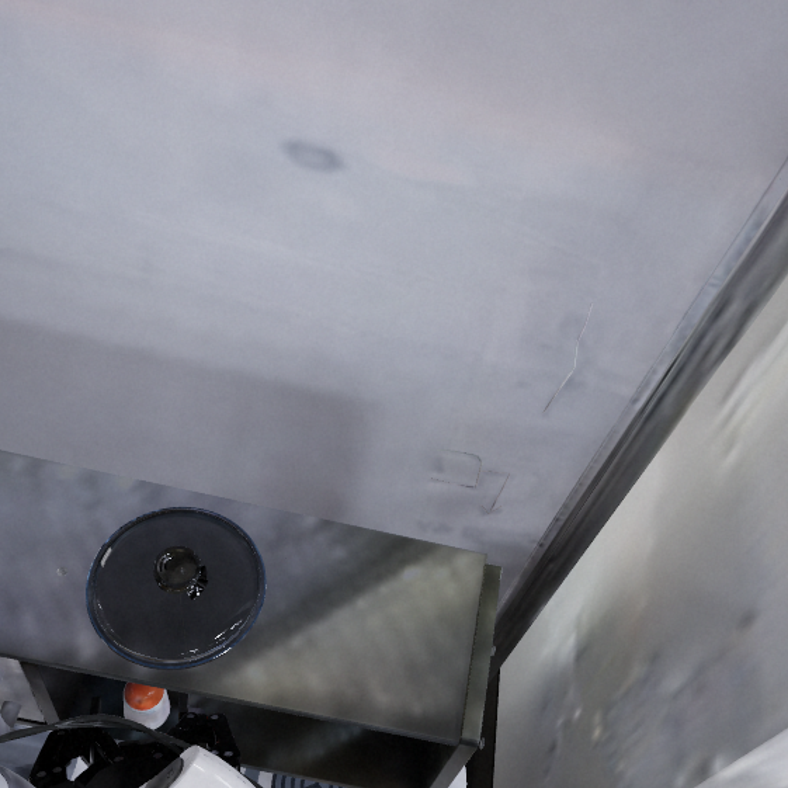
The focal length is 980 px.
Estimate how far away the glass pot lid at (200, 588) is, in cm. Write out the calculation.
Actual size ≈ 12.2 cm
Endpoints: (85, 588), (265, 588)
Apparent size = 265 - 85 = 180 px
Depth = focal length * actual size / apparent size = 980 * 12.2 / 180 = 66.4 cm
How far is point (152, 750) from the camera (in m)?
0.700
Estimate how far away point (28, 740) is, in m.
0.957
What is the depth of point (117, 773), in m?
0.637
